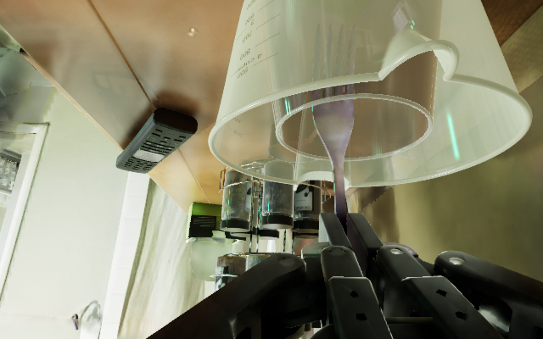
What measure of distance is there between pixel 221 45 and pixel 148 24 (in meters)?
0.057

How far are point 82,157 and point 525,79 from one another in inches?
74.84

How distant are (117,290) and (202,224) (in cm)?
100.7

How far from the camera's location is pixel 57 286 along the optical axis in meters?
1.578

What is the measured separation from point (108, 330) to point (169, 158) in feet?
4.321

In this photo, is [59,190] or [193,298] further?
[59,190]

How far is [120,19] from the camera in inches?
10.28

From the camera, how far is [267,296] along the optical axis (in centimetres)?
10.3

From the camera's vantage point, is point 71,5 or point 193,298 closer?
point 71,5

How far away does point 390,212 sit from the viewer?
0.503 metres

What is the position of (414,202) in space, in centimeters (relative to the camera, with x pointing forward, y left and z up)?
(42.7, -17.3, -4.0)

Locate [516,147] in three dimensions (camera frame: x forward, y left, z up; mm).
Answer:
(259, -180, 16)

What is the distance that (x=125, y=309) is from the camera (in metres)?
1.379

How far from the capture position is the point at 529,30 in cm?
24.4

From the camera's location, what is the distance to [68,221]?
1671 millimetres

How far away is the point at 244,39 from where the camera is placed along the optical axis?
0.148m

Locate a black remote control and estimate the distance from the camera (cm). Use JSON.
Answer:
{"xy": [167, 122], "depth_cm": 38.3}

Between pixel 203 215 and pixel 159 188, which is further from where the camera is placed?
pixel 159 188

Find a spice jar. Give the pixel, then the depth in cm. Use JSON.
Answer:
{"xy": [282, 205], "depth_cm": 47.5}
